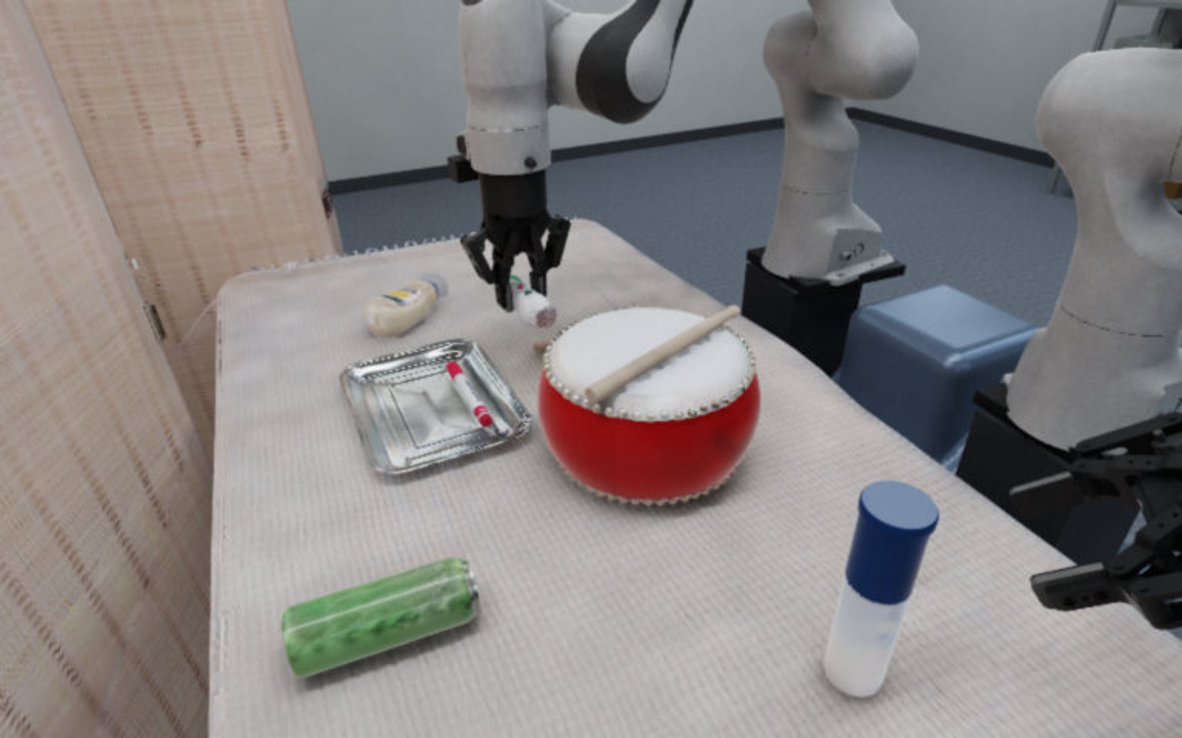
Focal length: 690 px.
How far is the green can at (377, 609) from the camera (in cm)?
54.4
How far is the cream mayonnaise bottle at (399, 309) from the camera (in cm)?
109.5
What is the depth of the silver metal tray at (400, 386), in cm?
82.7
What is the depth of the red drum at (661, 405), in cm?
69.6
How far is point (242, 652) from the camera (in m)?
0.568
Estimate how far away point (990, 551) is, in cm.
64.4
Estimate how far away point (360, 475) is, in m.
0.754
